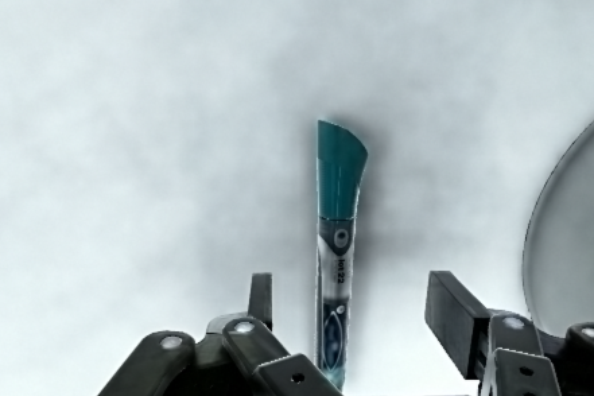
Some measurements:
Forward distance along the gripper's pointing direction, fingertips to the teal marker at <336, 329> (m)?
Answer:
Looks like 0.024 metres.
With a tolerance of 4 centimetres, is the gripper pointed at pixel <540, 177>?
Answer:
No.
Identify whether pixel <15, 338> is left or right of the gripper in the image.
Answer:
Should be left.
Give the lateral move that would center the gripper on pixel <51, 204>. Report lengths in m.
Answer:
Should be 0.126 metres left.
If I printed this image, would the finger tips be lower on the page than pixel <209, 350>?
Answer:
No.
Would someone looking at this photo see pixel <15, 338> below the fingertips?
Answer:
Yes.
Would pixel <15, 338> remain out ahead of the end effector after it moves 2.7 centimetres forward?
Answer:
Yes.
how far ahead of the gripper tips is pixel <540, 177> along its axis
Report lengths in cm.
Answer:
4.1 centimetres forward.
